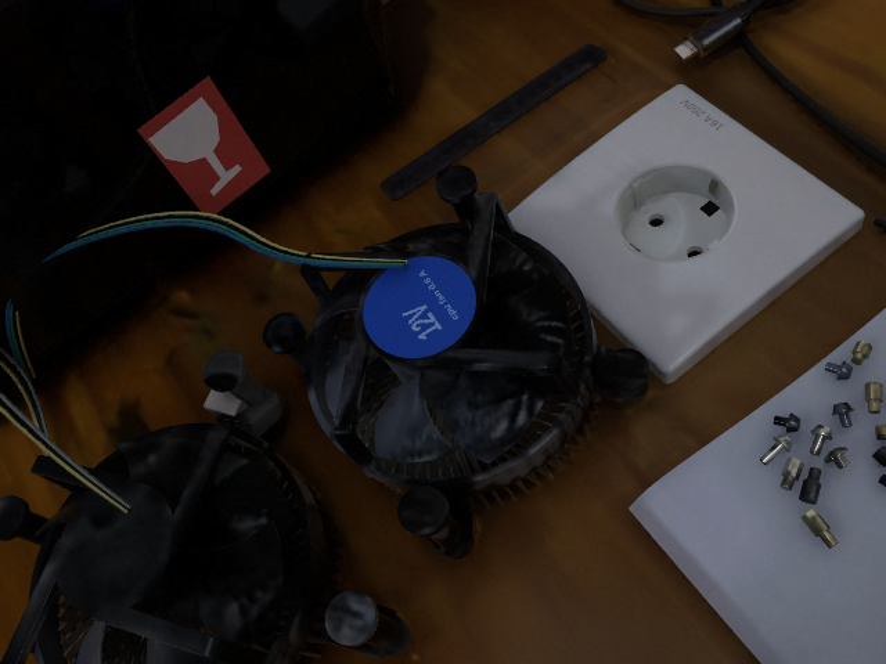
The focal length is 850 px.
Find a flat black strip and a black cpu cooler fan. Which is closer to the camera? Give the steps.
Flat black strip: at (557, 72), depth ≈ 34.0 cm
Black cpu cooler fan: at (457, 314), depth ≈ 23.8 cm
Depths: 23.8 < 34.0
Answer: black cpu cooler fan
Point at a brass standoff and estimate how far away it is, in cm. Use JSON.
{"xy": [813, 516], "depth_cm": 23.7}
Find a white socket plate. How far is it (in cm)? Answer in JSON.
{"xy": [694, 262], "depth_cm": 27.5}
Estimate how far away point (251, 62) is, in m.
0.28
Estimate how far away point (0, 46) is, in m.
0.23
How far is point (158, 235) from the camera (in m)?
0.31
